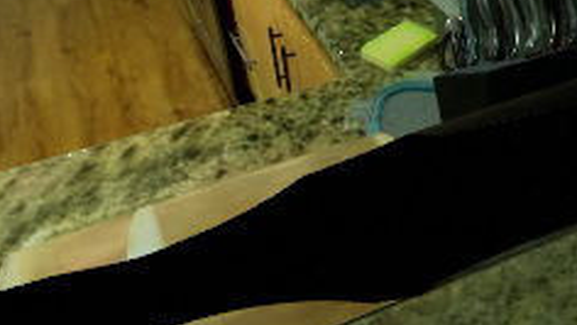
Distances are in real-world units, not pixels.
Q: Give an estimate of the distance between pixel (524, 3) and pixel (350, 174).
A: Around 53.3 cm, point to point.
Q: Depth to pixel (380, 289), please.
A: It's roughly 1.8 cm from the lens.
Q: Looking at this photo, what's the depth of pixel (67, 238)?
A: Close to 65.3 cm.
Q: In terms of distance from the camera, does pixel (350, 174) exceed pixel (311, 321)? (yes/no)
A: No
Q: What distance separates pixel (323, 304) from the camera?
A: It's roughly 54.0 cm from the lens.
